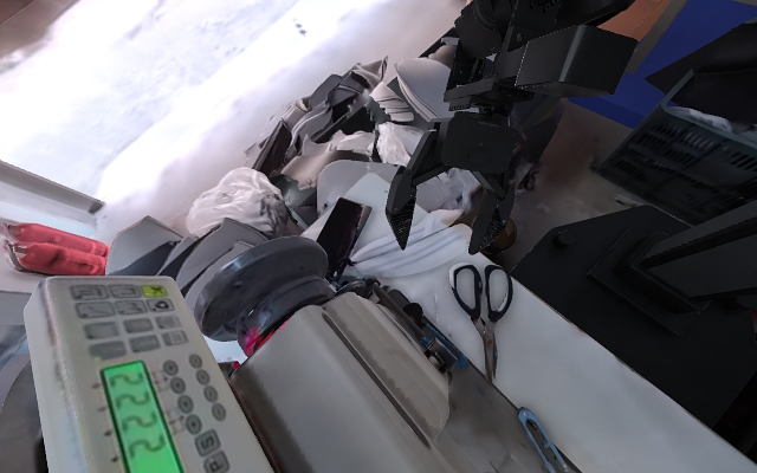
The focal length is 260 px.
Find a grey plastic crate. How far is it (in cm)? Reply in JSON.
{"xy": [713, 163], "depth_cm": 86.2}
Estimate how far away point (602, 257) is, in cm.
82.5
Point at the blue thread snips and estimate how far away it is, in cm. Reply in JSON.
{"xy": [523, 410], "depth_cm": 32.7}
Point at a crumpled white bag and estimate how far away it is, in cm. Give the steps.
Pixel: (266, 205)
Endpoints: (196, 199), (285, 203)
Span in the image = √((285 − 196)² + (203 − 199)²) = 89 px
Physical span ≈ 29.1 cm
Depth = focal length × physical span ÷ span in the image = 260 × 29.1 ÷ 89 = 85.0 cm
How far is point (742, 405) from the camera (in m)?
0.707
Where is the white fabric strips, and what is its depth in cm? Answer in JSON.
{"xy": [412, 258], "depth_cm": 42.9}
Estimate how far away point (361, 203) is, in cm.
48.7
